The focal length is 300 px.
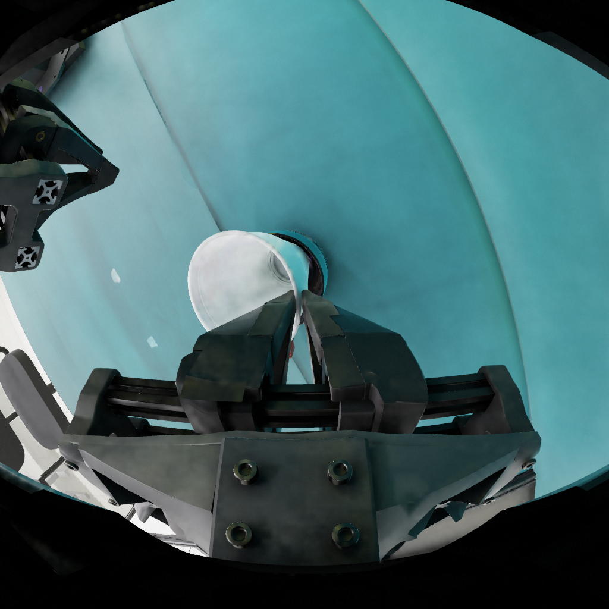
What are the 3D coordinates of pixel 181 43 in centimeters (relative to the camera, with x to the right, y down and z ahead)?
(-13.4, -28.3, 22.2)

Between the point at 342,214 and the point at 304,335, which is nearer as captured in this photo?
the point at 342,214

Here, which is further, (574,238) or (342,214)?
(342,214)

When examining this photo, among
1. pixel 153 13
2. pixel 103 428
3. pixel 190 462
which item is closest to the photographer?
pixel 190 462

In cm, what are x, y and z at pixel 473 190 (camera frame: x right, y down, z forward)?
(15.3, -10.4, 23.1)

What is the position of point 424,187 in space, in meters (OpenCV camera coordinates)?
(0.107, -0.104, 0.241)

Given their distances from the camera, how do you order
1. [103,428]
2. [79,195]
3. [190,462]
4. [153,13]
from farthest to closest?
[153,13] → [79,195] → [103,428] → [190,462]

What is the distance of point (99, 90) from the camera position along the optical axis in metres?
0.247

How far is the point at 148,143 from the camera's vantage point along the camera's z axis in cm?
26.2

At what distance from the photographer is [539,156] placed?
0.451 ft

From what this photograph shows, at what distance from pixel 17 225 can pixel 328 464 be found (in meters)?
0.122

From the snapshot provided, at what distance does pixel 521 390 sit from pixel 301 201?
32.2 centimetres

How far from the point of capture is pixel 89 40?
222mm

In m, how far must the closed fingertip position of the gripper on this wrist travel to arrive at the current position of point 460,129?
0.202

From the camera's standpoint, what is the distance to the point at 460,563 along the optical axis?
0.42 inches

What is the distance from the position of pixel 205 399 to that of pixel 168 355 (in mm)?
297

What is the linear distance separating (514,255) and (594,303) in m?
0.095

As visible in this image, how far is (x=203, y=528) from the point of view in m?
0.048

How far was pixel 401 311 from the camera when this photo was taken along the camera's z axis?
27.8 centimetres

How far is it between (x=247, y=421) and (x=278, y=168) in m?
0.234

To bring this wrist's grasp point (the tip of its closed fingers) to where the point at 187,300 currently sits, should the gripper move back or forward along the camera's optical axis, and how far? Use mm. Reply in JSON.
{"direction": "forward", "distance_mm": 144}

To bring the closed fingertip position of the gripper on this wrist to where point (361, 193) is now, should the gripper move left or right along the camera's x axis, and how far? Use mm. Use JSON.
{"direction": "right", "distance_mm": 54}

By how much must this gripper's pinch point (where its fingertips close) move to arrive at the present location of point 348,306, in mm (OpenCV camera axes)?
(45, 4, 119)

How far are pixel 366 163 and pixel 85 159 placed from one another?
216mm

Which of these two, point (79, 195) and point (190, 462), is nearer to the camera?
point (190, 462)

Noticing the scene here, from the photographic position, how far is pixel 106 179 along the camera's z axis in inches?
5.92

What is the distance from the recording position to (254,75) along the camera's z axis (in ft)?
0.752
